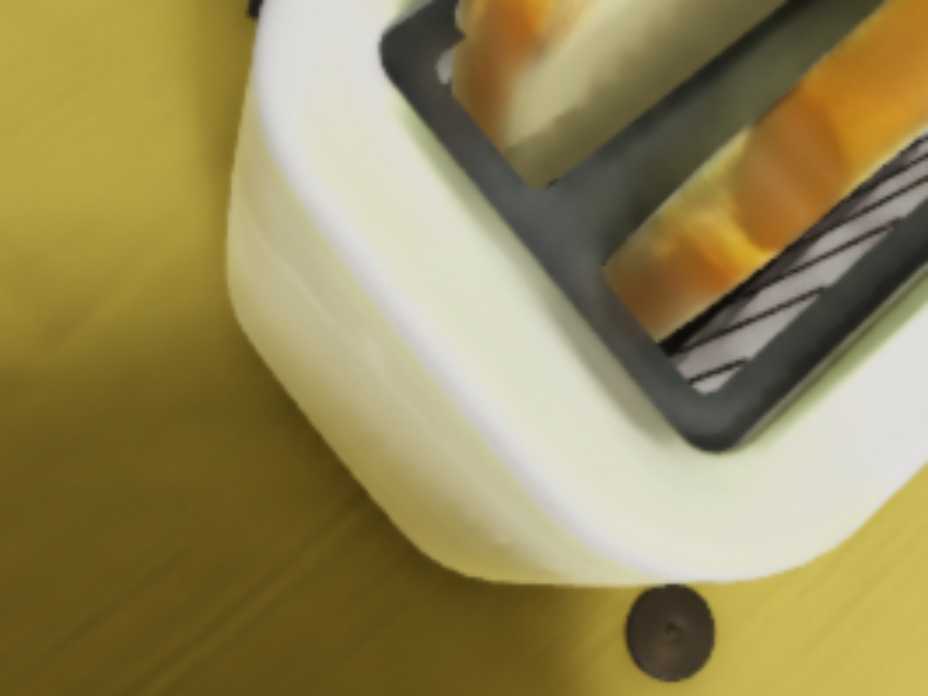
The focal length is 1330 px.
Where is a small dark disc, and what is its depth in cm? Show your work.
Position in the image: (681, 634)
Endpoints: (623, 633), (713, 633)
Size in the image = 713 - 623 = 90 px
Real size: about 2.4 cm
Depth = focal length * real size / size in the image = 1330 * 2.4 / 90 = 35.5 cm
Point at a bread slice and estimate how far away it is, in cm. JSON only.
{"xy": [849, 85], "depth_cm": 17.8}
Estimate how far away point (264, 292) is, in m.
0.27
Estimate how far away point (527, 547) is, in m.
0.23
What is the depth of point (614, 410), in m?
0.19
